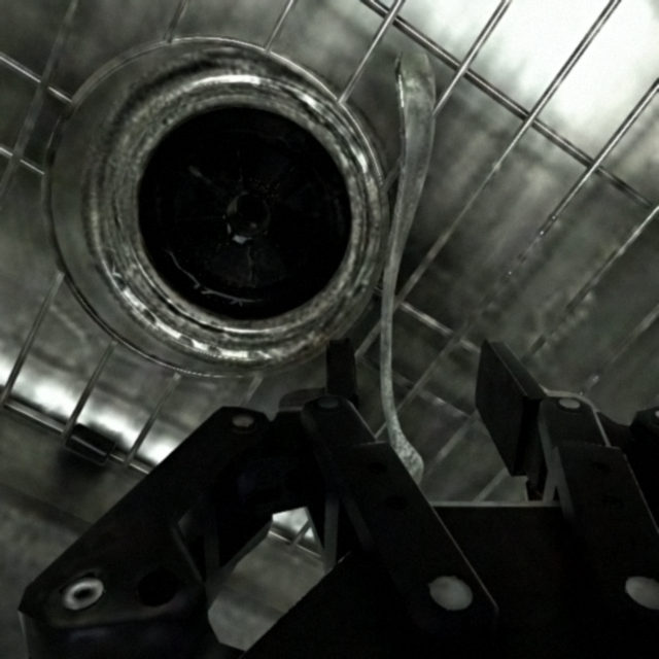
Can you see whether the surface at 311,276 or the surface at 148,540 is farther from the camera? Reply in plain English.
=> Of the surface at 311,276 and the surface at 148,540, the more distant from the viewpoint is the surface at 311,276.
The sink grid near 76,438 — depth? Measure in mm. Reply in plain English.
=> The camera sees the sink grid near 76,438 at a depth of 229 mm.
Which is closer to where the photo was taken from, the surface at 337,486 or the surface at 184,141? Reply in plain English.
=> Of the surface at 337,486 and the surface at 184,141, the lower depth value goes to the surface at 337,486.
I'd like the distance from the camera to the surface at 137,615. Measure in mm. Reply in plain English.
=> As far as I can tell, the surface at 137,615 is 73 mm from the camera.
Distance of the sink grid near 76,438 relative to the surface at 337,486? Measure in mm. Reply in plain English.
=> As the crow flies, the surface at 337,486 to the sink grid near 76,438 is 167 mm.
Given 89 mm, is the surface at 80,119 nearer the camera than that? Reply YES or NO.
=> NO.
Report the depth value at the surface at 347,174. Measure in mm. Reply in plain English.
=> Along the camera's viewing axis, the surface at 347,174 is 219 mm out.
